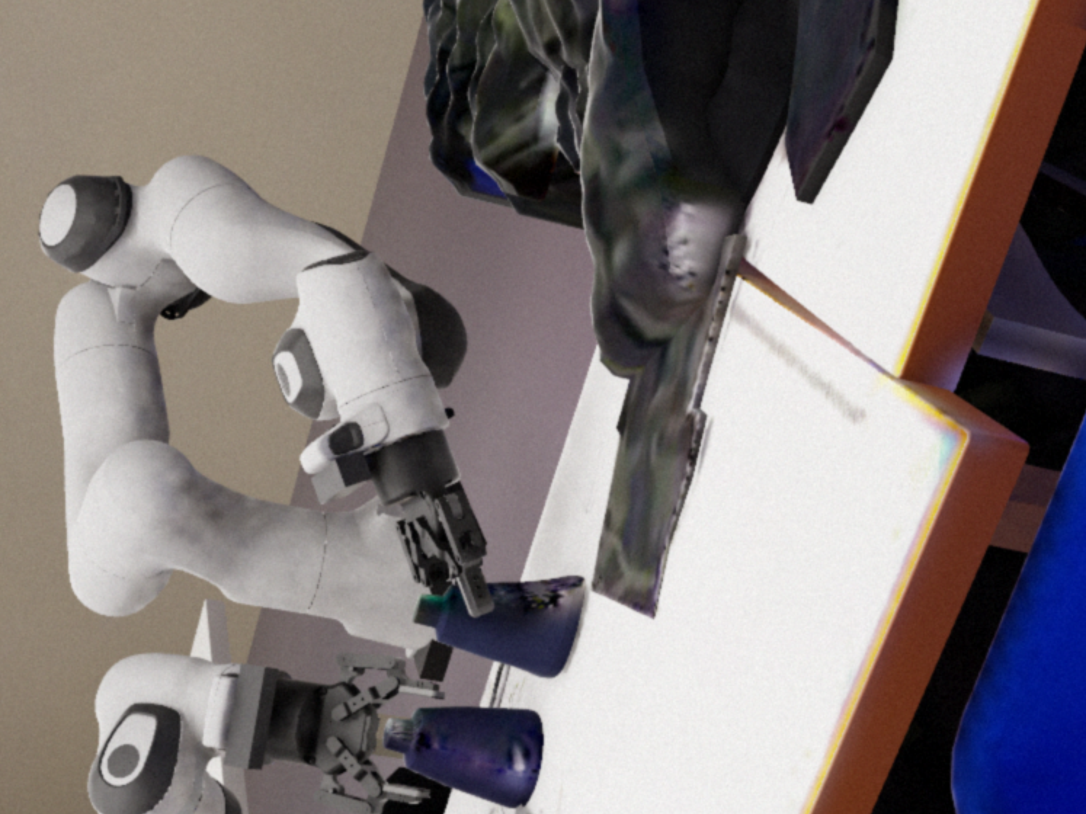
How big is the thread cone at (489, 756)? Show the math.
Real span ≈ 12.3 cm
Edges: (402, 753), (541, 759)
Span in the image = √((541 - 402)² + (759 - 753)²) = 139 px
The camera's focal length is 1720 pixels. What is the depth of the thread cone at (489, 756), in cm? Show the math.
Depth = focal length · real span / span in the image = 1720 · 12.3 / 139 = 152.2 cm
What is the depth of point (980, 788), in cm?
112.5
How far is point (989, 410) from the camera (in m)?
1.803
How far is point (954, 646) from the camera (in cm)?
164.5
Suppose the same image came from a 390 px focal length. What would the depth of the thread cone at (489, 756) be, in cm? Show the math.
Depth = focal length · real span / span in the image = 390 · 12.3 / 139 = 34.5 cm
